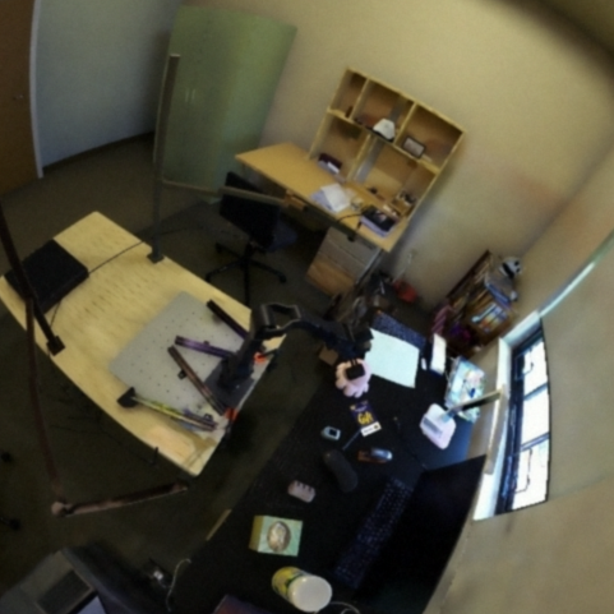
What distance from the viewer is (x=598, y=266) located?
116.0cm

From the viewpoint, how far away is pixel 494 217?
6.980ft

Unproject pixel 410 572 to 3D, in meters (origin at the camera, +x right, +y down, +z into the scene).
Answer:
(0.282, 0.718, 0.578)

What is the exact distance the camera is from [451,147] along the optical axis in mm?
1970

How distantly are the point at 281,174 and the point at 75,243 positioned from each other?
1.523 m

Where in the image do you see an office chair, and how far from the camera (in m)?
[253, 213], 1.786 m

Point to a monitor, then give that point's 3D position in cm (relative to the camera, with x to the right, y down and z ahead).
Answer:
(386, 581), at (22.9, 78.2, 60.9)

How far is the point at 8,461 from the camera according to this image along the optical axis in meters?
0.941

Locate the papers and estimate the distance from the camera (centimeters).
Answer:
[341, 202], 216.2 centimeters

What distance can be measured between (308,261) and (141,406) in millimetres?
2146

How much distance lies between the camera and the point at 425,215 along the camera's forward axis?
8.031 ft

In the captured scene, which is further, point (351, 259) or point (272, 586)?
point (351, 259)

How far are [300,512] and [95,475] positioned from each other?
115.6 cm

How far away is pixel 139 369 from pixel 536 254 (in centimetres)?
263.0

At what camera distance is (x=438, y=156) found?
2.064 metres

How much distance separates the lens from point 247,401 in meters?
1.791

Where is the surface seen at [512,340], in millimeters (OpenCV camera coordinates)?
(1397, 232, 1761)

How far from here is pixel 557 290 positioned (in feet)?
4.681

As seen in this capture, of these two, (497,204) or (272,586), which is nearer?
(272,586)

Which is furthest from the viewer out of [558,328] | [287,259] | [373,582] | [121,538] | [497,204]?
[287,259]
